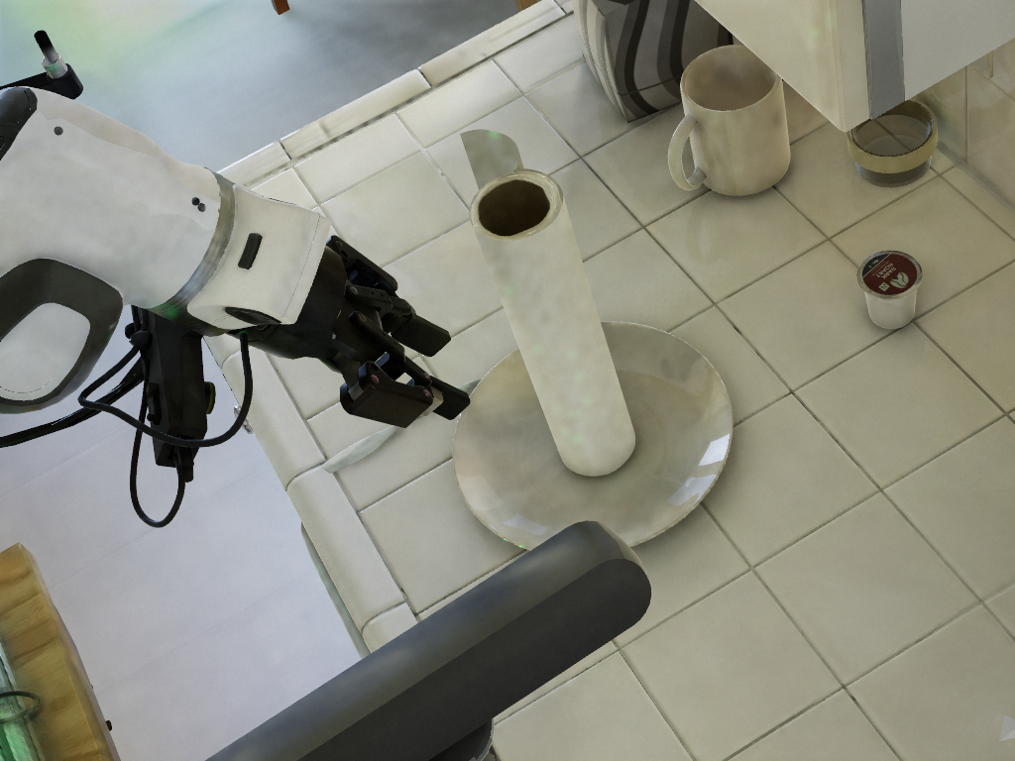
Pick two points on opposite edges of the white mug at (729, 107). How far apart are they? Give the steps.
Physical size ≈ 12.5 cm
Opposite edges: (729, 45), (729, 195)
Size in pixels = 195 - 45 = 150 px
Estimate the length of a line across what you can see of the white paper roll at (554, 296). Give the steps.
Physical size ≈ 5.9 cm
Opposite edges: (505, 312), (589, 286)
Size in pixels = √((589 - 505)² + (312 - 286)²) = 88 px
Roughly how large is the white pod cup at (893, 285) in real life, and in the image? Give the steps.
Physical size ≈ 6.1 cm
Opposite edges: (881, 250), (906, 324)
Size in pixels = √((906 - 881)² + (324 - 250)²) = 78 px
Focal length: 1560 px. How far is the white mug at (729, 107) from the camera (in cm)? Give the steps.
Depth = focal length · physical size / size in pixels = 1560 · 12.5 / 150 = 130.0 cm
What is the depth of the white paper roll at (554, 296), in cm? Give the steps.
Depth = focal length · physical size / size in pixels = 1560 · 5.9 / 88 = 104.6 cm
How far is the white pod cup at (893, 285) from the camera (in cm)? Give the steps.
Depth = focal length · physical size / size in pixels = 1560 · 6.1 / 78 = 122.0 cm
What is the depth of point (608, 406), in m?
1.133
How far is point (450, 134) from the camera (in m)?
1.469
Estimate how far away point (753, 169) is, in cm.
131.0
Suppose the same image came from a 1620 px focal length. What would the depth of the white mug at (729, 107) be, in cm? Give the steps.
Depth = focal length · physical size / size in pixels = 1620 · 12.5 / 150 = 135.0 cm
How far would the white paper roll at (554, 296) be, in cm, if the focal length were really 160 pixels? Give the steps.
Depth = focal length · physical size / size in pixels = 160 · 5.9 / 88 = 10.7 cm
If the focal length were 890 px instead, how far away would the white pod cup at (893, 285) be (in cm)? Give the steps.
Depth = focal length · physical size / size in pixels = 890 · 6.1 / 78 = 69.6 cm
